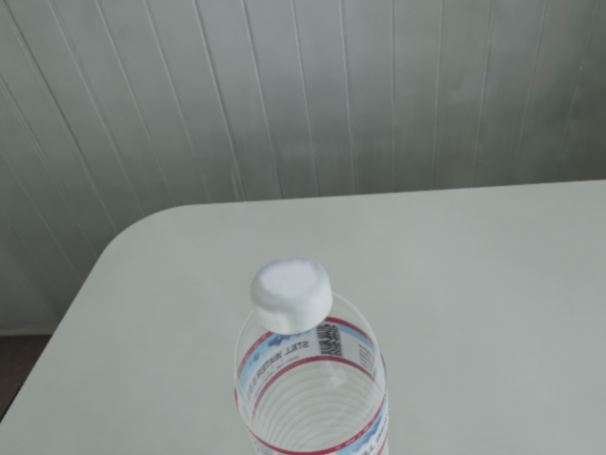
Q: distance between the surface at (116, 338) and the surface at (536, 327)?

34.6cm.

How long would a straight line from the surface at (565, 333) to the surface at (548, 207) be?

15.8cm.

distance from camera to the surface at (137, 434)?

34.1cm.

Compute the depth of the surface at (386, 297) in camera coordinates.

40.6cm.

